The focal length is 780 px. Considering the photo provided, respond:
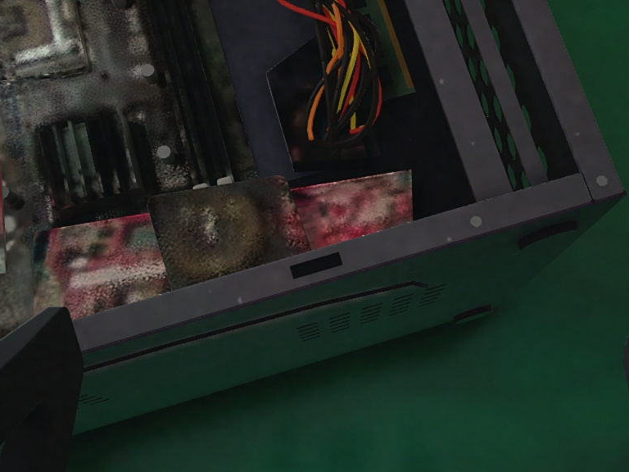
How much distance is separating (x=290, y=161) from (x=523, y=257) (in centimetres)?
15.0

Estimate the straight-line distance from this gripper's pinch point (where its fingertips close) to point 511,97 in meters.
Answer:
0.115

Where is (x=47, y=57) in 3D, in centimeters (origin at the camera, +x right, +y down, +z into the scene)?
(-12.7, -8.5, 37.8)

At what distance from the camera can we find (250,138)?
0.372m

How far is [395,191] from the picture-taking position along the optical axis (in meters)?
0.338

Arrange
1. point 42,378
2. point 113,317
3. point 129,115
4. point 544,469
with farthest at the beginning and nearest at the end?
point 129,115 > point 544,469 > point 113,317 > point 42,378

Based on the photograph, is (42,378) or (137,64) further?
(137,64)

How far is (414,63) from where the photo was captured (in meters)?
0.379

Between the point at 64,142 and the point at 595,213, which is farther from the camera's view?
the point at 64,142

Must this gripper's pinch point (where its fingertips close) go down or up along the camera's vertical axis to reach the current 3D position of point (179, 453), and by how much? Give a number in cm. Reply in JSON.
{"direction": "down", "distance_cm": 8.4}

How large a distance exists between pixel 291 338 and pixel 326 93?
0.423 feet

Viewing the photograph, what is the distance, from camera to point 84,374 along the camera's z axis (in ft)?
0.729

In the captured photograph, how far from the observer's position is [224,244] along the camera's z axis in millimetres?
314

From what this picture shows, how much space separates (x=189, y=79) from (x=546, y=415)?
0.759 ft

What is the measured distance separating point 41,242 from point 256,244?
97mm

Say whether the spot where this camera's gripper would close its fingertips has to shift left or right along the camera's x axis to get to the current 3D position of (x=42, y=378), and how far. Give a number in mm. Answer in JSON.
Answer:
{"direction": "left", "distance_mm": 45}

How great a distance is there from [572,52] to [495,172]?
0.230 m

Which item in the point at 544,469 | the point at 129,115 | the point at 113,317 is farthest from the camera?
the point at 129,115

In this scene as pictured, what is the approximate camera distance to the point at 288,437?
0.360 m

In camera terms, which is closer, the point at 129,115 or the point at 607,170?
the point at 607,170

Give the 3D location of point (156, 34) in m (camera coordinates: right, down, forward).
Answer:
(-0.075, -0.096, 0.378)

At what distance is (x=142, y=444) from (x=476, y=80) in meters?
0.219

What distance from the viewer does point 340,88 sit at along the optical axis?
34.4cm

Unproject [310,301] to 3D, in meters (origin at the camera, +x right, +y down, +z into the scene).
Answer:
(-0.001, 0.018, 0.214)

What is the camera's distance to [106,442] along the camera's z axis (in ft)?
1.192

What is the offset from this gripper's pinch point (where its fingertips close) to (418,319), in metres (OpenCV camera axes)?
(0.038, 0.019, 0.198)

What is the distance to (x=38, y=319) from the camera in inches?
4.65
